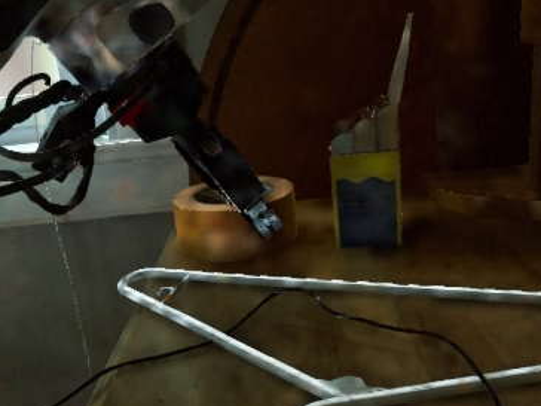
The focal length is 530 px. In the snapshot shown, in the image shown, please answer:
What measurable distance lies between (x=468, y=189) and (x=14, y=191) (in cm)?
42.6

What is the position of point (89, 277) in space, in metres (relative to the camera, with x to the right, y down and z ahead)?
(-0.254, 0.104, 0.722)

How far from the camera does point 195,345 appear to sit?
331 millimetres

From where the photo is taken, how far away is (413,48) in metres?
0.58

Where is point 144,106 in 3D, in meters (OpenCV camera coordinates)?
(-0.094, -0.072, 0.385)

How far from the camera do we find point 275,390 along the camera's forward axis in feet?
0.94

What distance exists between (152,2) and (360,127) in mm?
195

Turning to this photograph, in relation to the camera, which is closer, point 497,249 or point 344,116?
point 497,249

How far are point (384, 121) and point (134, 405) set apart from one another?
0.29 metres

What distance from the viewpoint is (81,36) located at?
0.35 meters

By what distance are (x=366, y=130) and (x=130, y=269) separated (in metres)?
0.42

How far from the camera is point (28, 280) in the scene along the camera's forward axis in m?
0.72

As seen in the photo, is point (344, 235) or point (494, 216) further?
point (494, 216)

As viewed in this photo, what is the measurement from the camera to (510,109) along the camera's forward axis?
1.922ft

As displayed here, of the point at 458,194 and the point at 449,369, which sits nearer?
the point at 449,369

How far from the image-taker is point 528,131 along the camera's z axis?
0.59m

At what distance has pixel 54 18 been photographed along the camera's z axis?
0.34 m
